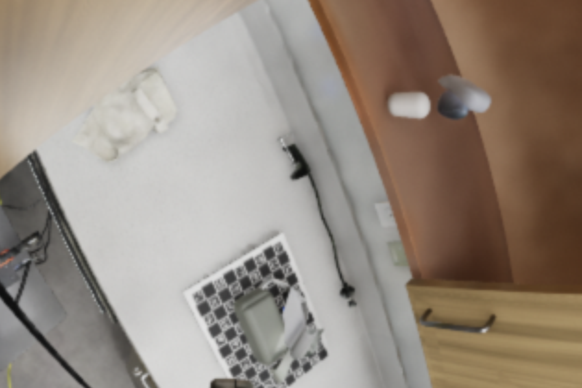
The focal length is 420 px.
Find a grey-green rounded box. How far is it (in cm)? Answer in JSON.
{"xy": [259, 329], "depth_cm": 90.4}
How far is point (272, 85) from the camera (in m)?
1.073
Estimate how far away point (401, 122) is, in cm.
54.4
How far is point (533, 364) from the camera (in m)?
0.417
